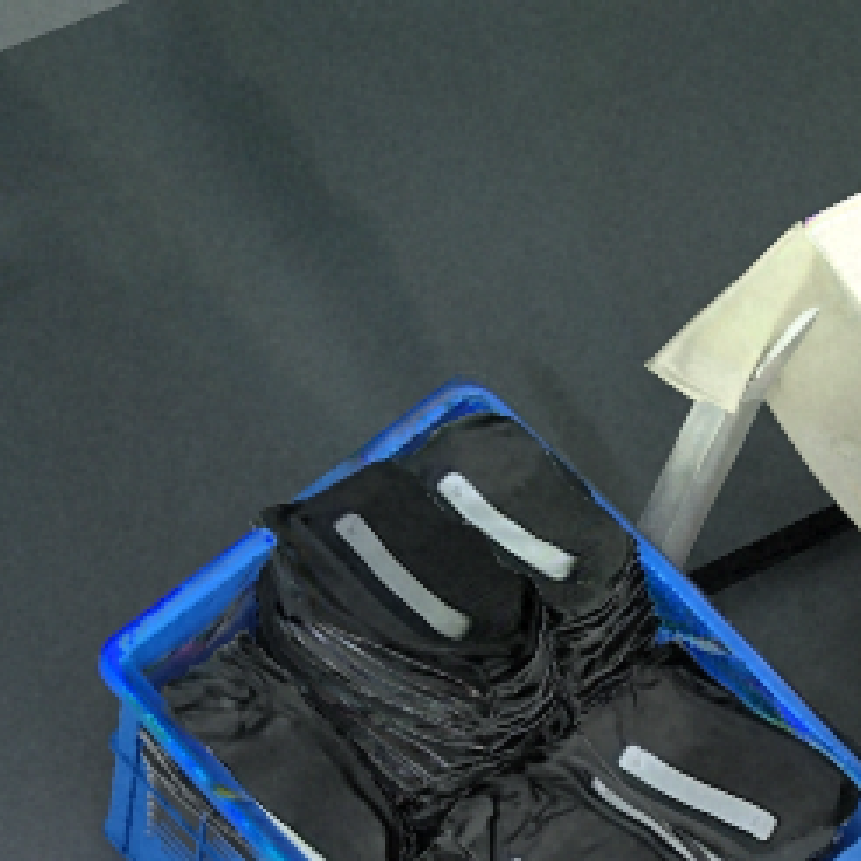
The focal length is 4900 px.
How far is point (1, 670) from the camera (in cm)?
482.7
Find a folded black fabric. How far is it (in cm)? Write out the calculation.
Position in the image: (414, 600)
Edge pixels: (305, 497), (522, 671)
Size in pixels = √((522 − 305)² + (671 − 497)²) = 278 px
True size ≈ 26.7 cm
Depth = focal length × true size ÷ size in pixels = 4900 × 26.7 ÷ 278 = 470.6 cm
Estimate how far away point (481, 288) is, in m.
5.17
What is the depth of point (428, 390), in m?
5.09
